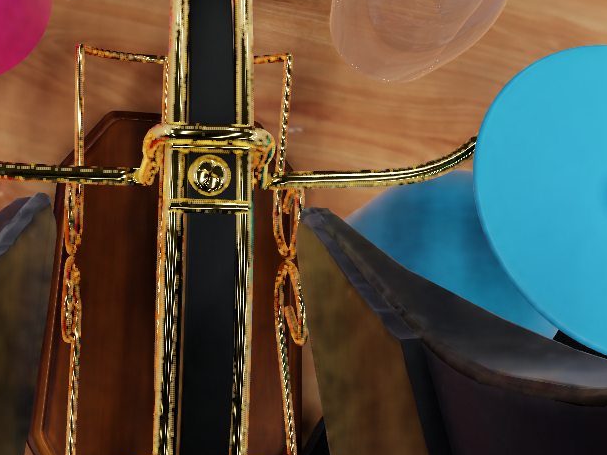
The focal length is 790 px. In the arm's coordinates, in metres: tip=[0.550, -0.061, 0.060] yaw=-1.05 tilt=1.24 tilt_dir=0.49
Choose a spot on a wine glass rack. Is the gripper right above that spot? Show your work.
Wine glass rack: at (136, 296)
Going straight down, the gripper lands at: (168, 219)
Offset right in the image ≈ -0.005 m
Offset up in the image ≈ 0.028 m (measured parallel to the ground, though from here the point appears below the landing spot)
Image right, in the arm's axes = (cos(yaw), sin(yaw)) = (cos(-1.05), sin(-1.05)) = (0.498, -0.867)
Image up, in the arm's axes = (-sin(yaw), cos(yaw)) = (0.867, 0.498)
Move = offset right * image right + offset up * image up = -0.005 * (0.498, -0.867) + 0.028 * (0.867, 0.498) = (0.022, 0.018) m
New position = tip + move = (0.550, -0.061) + (0.022, 0.018) = (0.572, -0.043) m
Distance to move = sqrt(0.022^2 + 0.018^2) = 0.028 m
Lined up (within 0.02 m)? 0.028 >= 0.02, so no
